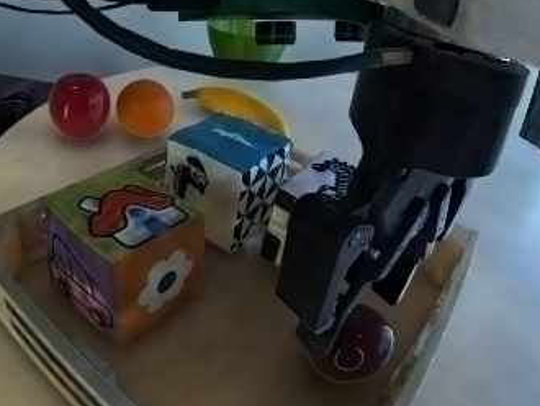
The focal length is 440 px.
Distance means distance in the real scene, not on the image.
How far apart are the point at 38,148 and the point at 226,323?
31.5 centimetres

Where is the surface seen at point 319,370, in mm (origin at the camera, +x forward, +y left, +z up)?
(260, -34, -104)

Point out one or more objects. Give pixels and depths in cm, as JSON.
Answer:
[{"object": "red apple", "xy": [85, 103], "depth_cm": 44.5}, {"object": "colorful plush cube", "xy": [126, 252], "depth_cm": 22.9}, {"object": "orange fruit", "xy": [144, 99], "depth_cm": 47.0}]

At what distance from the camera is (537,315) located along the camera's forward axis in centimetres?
36.4

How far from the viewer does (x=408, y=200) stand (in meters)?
0.190

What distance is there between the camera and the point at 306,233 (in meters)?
0.169

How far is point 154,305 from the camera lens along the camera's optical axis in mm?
269

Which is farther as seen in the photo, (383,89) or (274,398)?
(274,398)

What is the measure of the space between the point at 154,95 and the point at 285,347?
321 millimetres

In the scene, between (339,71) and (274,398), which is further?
(274,398)

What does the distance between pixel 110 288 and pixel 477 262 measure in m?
0.355

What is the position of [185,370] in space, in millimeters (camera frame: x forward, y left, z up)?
(261, 49, -107)

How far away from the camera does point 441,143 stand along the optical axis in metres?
0.158

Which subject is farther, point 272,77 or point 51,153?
point 51,153

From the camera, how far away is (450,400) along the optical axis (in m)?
0.279

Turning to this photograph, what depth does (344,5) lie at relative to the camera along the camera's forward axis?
0.178 metres

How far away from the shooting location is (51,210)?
0.806 feet

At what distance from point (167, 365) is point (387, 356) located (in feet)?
0.442
